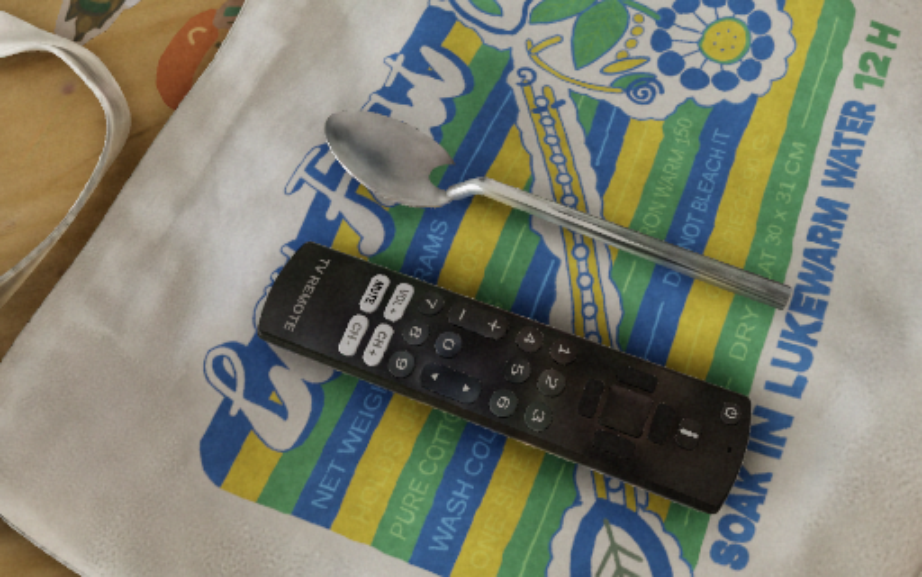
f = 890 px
real length of the black remote at pixel [586, 399]? [centimeters] Round it. Tell me briefly.

Maybe 15 centimeters.

How much is the width of the black remote at pixel [586, 399]? [centimeters] Round it. Answer in a sentence.

My estimate is 4 centimeters.

Can you measure the black remote at pixel [586, 399] to the metal spoon at pixel [370, 143]? [centimeters] Round it. Answer in a sentence.

I'd say 12 centimeters.

What's the depth to the black remote at pixel [586, 399]? [centimeters] Round it. Answer in a sentence.

It's about 26 centimeters away.

